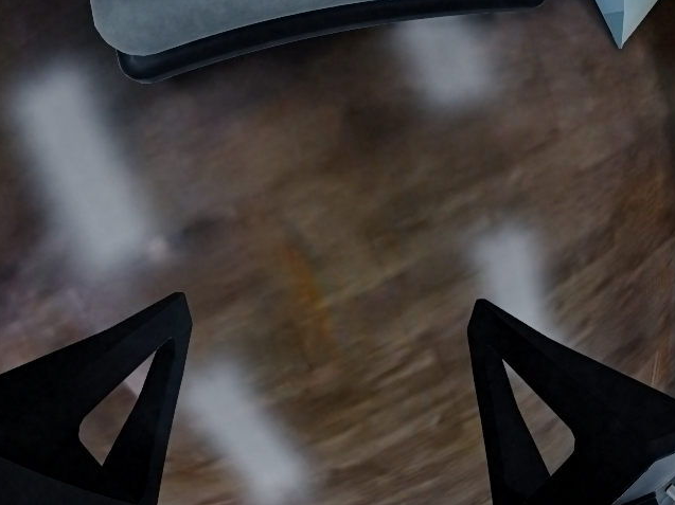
1. Tell me the distance between the camera and the surface at (554, 98). Don't use digits.
Nineteen inches.
2. Estimate how far the surface at (396, 296) lies from the surface at (207, 107) in the physical scene. Don't use digits.
Thirteen inches.
3. How much farther into the scene does the surface at (388, 232) lie than the surface at (207, 107)? Don't use digits.
Four inches.
